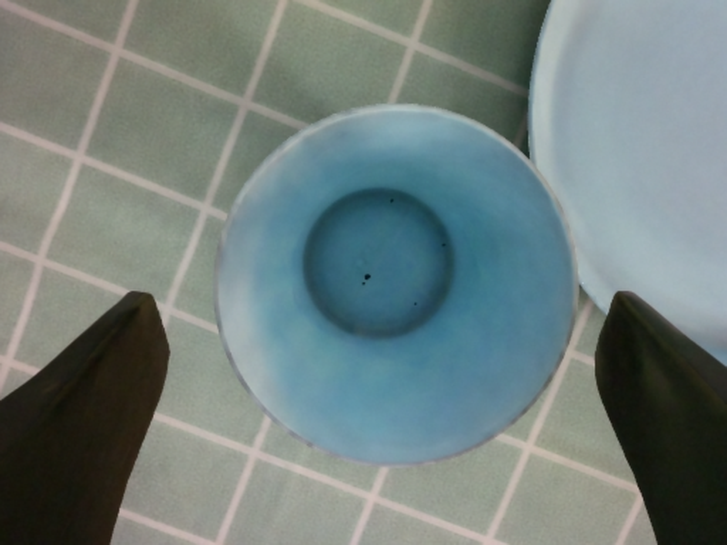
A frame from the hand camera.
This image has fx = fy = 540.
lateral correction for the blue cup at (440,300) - right
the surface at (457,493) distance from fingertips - 10.8 centimeters
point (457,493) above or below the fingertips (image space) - below
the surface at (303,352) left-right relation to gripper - left
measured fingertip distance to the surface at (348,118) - 4.5 centimeters
